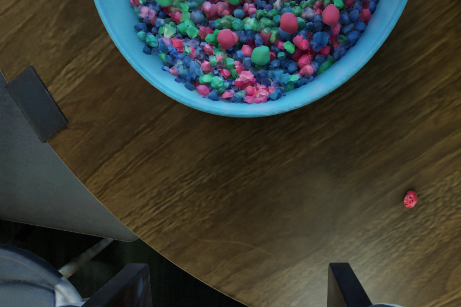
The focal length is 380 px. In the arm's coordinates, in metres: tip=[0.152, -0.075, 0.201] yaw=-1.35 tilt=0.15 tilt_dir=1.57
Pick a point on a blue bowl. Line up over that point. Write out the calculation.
Blue bowl: at (121, 23)
Where the gripper would land: (284, 214)
Gap right in the image ≈ -0.086 m
Gap up in the image ≈ 0.120 m
Image right, in the arm's axes = (cos(yaw), sin(yaw)) = (cos(-1.35), sin(-1.35)) = (0.219, -0.976)
Image up, in the arm's axes = (-sin(yaw), cos(yaw)) = (0.976, 0.219)
Move = gap right × image right + gap up × image up = -0.086 × (0.219, -0.976) + 0.120 × (0.976, 0.219) = (0.098, 0.110) m
Goal = tip + move = (0.152, -0.075) + (0.098, 0.110) = (0.250, 0.035) m
Length of the move = √(0.098² + 0.110²) = 0.147 m
Lined up already (within 0.02 m)? 0.147 ≥ 0.02, so no
